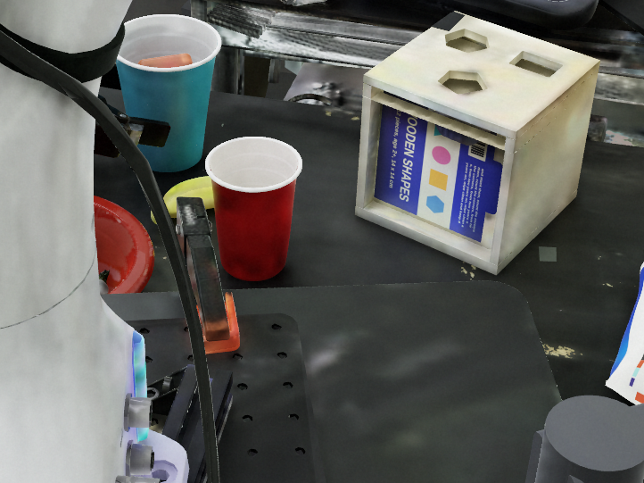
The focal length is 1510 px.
Operator: Quick sanity check: the white toothpaste tube at column 629, row 376 more than 500 mm out from the camera? Return a boolean.
Robot: True
Operator: Quick sanity check: the red cup at column 267, row 209 more than 2000 mm out from the camera? Return a boolean.
Robot: False
Operator: Quick sanity check: the wooden shape sorter box at column 437, row 203 more than 500 mm out from the camera? Return a boolean.
Robot: True
